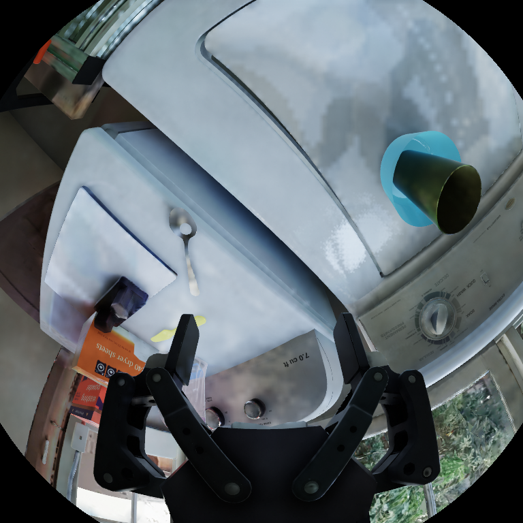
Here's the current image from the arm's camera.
Along the gripper's pointing direction, how far is the fingertip plane from the large timer knob at pixel column 434, row 320? Answer: Around 6.1 cm.
Q: lateral offset of the dryer knob at pixel column 250, row 411 from the end effector's fingertips. Answer: Left 2.7 cm.
Ignoring left-right and up-down, how far ahead of the fingers along the gripper's axis is the dryer knob at pixel column 250, row 411? Answer: Around 4.0 cm.
